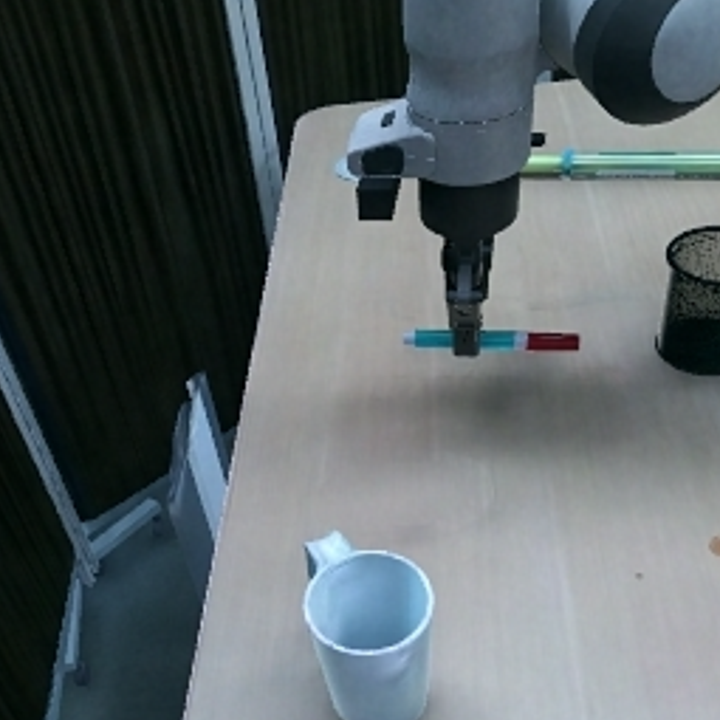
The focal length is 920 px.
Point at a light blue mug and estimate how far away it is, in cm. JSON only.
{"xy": [374, 597], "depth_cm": 59.8}
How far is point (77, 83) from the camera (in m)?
1.103
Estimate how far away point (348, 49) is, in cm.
134.8
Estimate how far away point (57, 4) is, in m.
1.043
